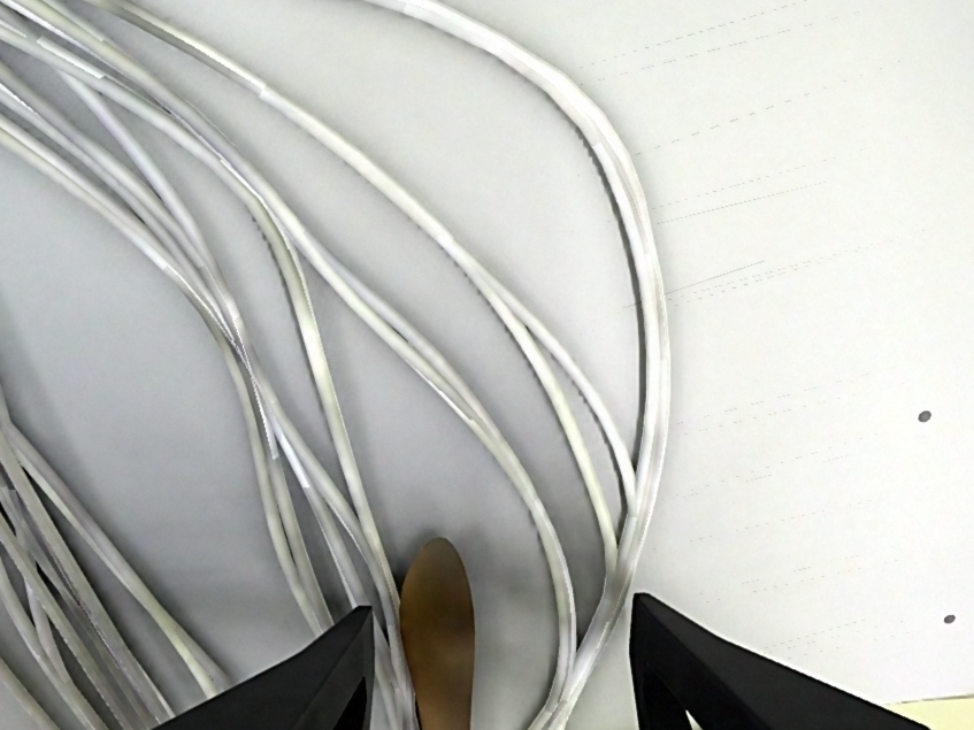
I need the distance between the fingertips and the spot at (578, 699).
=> approximately 31 mm
